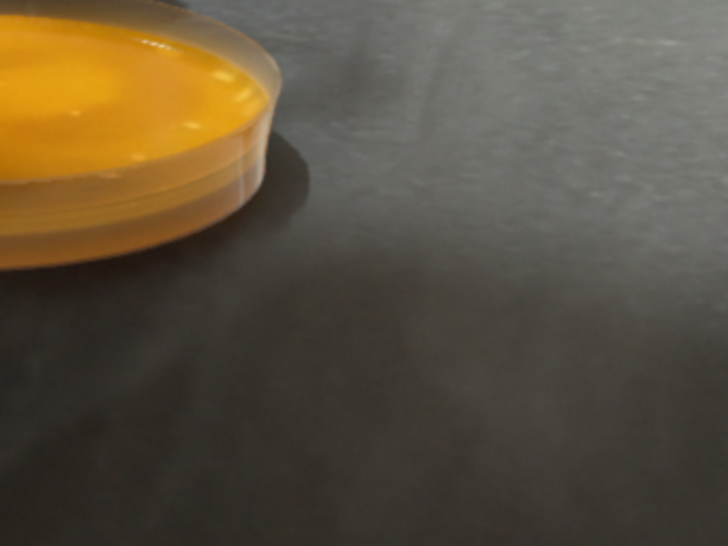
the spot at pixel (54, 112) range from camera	627mm
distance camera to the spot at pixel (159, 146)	612mm
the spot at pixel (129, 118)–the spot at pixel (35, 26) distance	54mm
